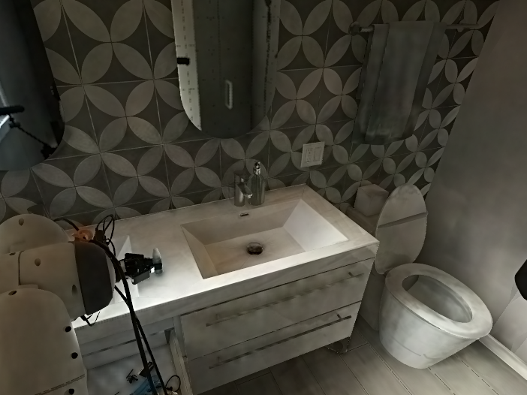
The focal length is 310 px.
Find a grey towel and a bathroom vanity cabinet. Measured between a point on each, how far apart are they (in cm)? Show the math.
Grey towel: at (402, 55), depth ~ 123.1 cm
Bathroom vanity cabinet: at (225, 359), depth ~ 114.7 cm
Gap in the image plane ~ 136.8 cm
Depth gap = 123.1 - 114.7 = 8.4 cm
Total distance = sqrt(gap in the image plane**2 + depth gap**2) = sqrt(136.8**2 + 8.4**2) = 137.1 cm
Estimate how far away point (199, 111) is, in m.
1.128
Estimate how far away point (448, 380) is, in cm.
157.6
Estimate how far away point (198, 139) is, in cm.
119.6
